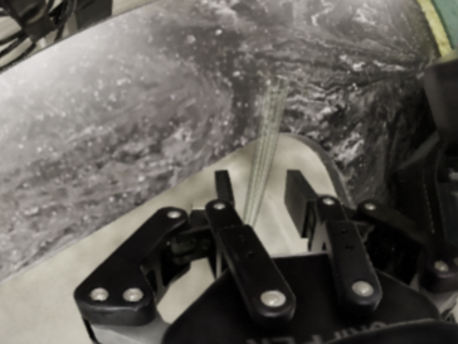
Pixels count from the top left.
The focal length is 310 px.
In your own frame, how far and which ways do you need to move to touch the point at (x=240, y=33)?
To bring the fingertips to the point at (x=240, y=33), the gripper must move 1.1 cm left, 8.2 cm up and 1.0 cm forward.
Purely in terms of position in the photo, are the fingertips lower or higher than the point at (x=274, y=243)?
The fingertips are higher in the photo.
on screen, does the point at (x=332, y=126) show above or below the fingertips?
In the shot, the point at (x=332, y=126) is above the fingertips.
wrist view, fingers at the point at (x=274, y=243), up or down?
For pointing at the point at (x=274, y=243), the required shift in the wrist image is down.
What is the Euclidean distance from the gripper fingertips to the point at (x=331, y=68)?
The separation between the fingertips and the point at (x=331, y=68) measures 8.3 cm.
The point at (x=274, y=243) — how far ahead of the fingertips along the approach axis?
The axial distance from the jaws to the point at (x=274, y=243) is 9.7 cm.
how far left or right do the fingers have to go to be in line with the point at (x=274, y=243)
The arm's lateral step to align the jaws with the point at (x=274, y=243) is 4.5 cm right.
